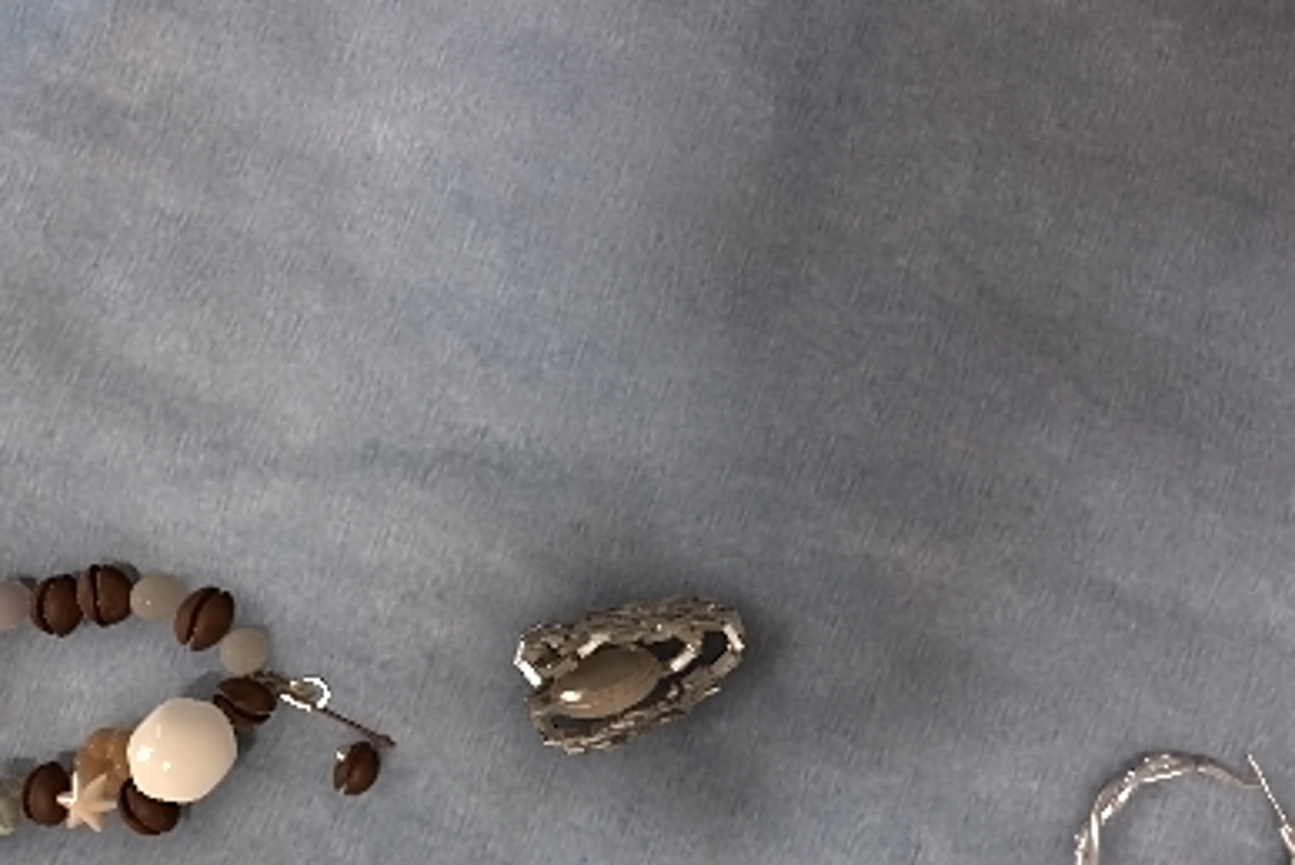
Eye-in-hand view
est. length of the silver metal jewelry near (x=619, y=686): 4.2 cm
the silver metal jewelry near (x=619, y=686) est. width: 2.6 cm
